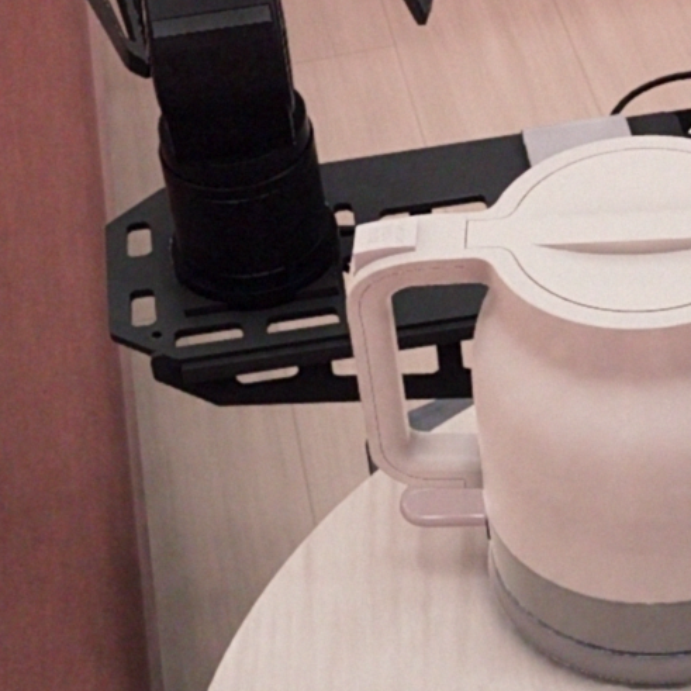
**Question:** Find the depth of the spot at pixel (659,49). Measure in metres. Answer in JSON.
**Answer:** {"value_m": 2.62}

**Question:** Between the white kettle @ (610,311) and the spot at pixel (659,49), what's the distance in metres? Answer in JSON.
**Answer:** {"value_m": 1.84}

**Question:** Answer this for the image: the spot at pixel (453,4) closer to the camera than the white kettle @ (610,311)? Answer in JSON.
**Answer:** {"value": false}

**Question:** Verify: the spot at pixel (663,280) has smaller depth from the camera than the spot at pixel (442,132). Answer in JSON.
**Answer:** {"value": true}

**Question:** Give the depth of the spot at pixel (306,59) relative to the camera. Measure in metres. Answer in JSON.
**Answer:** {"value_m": 2.69}

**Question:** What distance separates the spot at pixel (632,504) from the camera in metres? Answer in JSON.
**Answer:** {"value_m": 0.86}

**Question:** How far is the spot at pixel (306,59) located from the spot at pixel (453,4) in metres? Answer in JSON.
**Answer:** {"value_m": 0.20}

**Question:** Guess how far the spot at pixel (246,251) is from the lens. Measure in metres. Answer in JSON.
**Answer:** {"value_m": 1.15}

